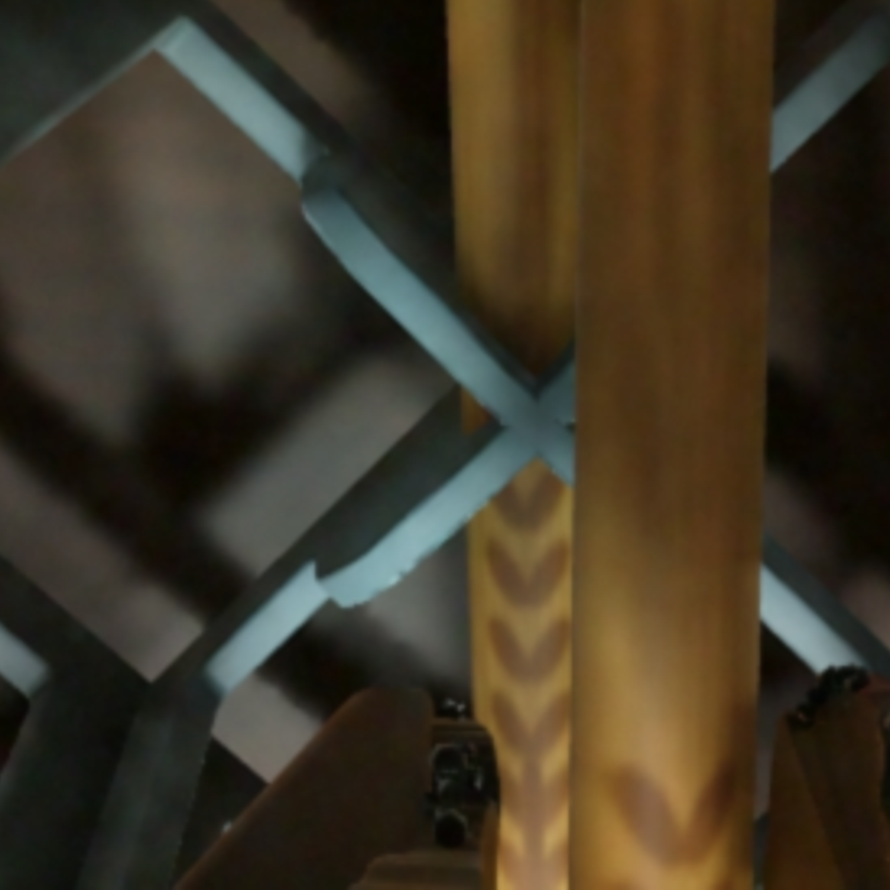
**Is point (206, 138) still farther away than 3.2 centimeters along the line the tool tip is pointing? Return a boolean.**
true

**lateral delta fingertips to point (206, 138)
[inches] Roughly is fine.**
left by 1

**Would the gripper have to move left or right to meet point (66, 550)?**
left

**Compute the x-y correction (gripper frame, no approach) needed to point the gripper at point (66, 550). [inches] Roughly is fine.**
left by 1, then down by 1

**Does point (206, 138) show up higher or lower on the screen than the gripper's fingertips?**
higher

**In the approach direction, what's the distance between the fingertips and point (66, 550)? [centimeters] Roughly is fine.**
6

